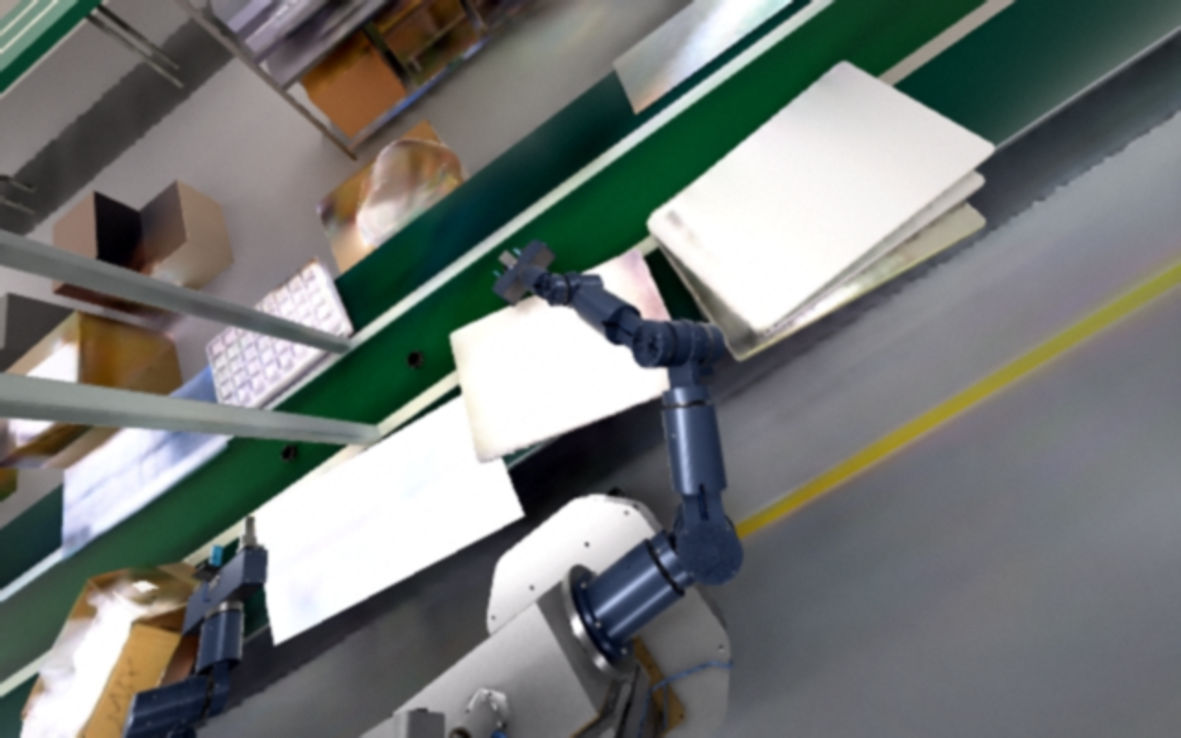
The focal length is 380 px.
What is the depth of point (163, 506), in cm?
115.4
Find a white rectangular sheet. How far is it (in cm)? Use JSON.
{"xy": [310, 563], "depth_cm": 95.4}
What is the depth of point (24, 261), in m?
0.578
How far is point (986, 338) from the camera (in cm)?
122.8
